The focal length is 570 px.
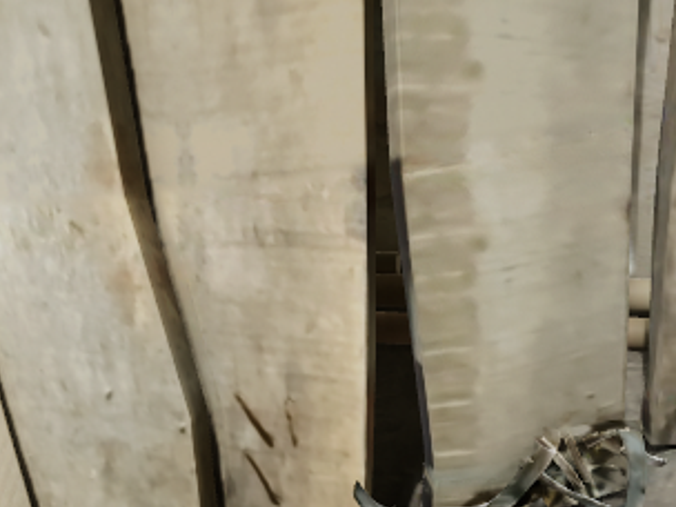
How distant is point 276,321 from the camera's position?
257 millimetres

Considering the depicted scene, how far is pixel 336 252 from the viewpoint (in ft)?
0.80

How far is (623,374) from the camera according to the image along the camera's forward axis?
0.27 meters

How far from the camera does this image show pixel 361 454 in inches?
9.94

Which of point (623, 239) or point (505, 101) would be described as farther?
point (623, 239)

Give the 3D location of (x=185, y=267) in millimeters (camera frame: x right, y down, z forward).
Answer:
(-65, 10, 267)

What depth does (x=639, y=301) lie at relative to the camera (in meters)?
0.42

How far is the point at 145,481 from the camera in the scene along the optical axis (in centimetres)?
26.5

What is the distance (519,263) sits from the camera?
0.25 m

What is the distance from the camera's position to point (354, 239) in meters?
0.24

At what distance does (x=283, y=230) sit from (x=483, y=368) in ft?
0.36

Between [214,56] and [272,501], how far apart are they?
200 millimetres

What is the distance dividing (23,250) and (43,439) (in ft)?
0.29

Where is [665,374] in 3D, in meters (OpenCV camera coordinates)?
(0.185, 0.068, 0.288)

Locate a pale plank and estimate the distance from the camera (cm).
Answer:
(52,239), 26.0 cm

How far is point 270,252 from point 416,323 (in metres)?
0.07
